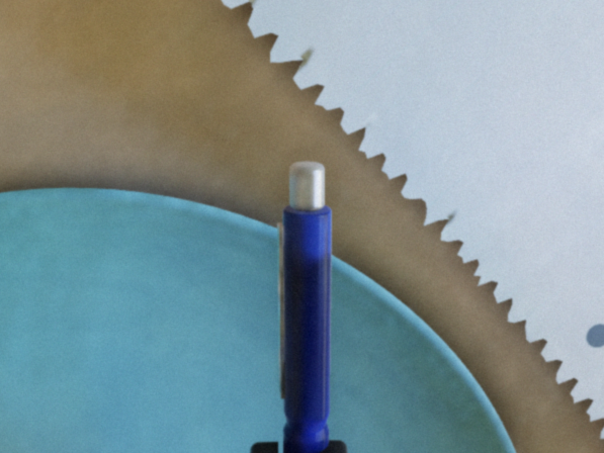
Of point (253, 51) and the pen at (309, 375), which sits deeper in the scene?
point (253, 51)
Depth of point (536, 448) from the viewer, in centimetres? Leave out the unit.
22.0
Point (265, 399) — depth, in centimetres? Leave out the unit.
20.7
